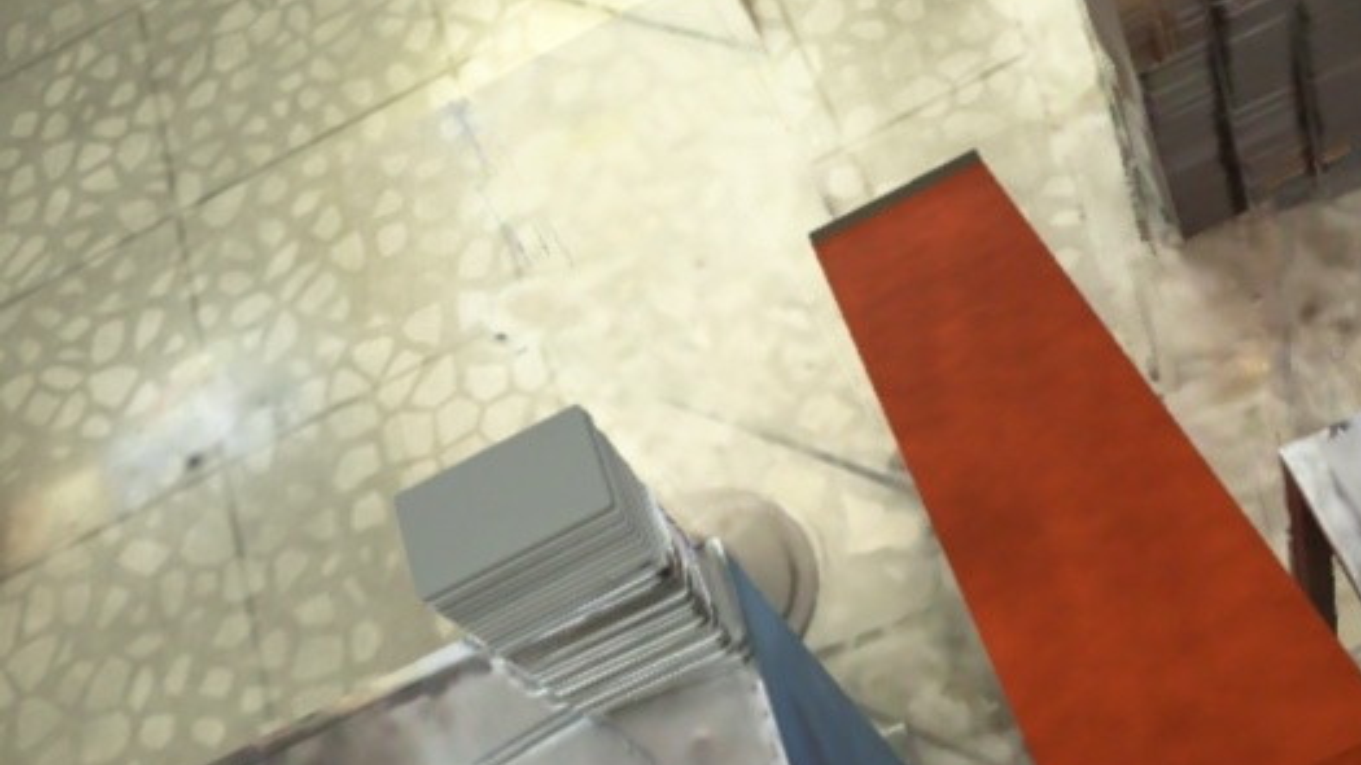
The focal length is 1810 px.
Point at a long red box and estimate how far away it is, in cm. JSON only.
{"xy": [1193, 737], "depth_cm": 143.0}
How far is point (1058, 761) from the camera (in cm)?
147.8
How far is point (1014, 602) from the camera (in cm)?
167.9
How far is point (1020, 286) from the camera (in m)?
2.19
